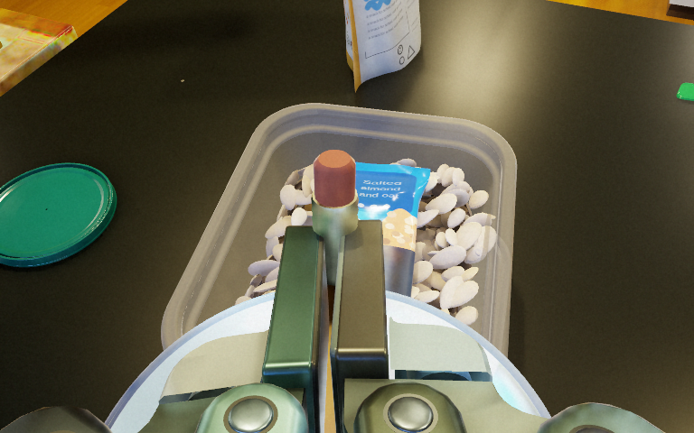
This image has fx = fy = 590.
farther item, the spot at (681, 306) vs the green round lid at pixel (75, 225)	the green round lid at pixel (75, 225)
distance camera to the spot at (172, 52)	52 centimetres
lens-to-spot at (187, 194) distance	41 centimetres
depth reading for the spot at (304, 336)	8 centimetres
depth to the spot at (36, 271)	37 centimetres
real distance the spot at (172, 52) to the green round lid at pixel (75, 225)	21 centimetres
